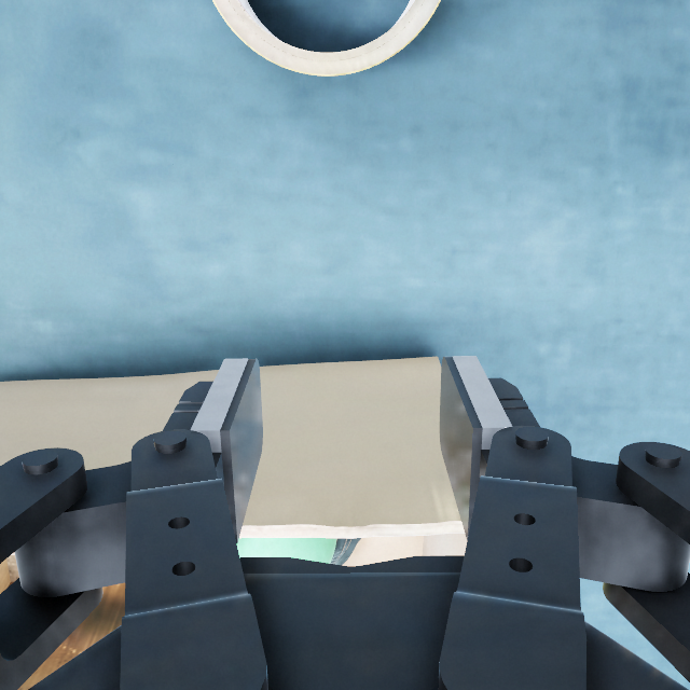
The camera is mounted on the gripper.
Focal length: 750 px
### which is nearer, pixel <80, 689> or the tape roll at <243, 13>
pixel <80, 689>

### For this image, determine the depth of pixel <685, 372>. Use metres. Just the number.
0.375

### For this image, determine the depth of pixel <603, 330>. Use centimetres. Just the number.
36.7

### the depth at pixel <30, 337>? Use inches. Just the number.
14.4

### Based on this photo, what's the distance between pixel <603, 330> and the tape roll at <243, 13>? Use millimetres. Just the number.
220

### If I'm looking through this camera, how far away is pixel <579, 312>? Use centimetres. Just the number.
36.4

